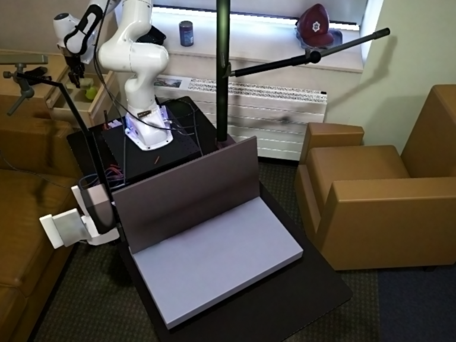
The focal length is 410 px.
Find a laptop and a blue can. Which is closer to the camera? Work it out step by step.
Laptop: pixel (196, 222), depth: about 136.0 cm
Blue can: pixel (188, 25), depth: about 219.6 cm
Compare the depths: 136.0 < 219.6
Closer to the camera: laptop
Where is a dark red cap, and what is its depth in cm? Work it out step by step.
Pixel: (309, 27)
Endpoints: (307, 8), (320, 46)
Size in the image = sqrt((320 - 307)^2 + (46 - 8)^2) = 40 px
True size: about 21.9 cm
Distance from the camera = focal length * true size / size in the image = 410 * 21.9 / 40 = 224.5 cm
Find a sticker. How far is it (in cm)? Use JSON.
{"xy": [177, 83], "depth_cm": 231.4}
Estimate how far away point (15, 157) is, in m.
2.046
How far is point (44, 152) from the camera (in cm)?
197.9
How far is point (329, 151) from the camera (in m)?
2.213
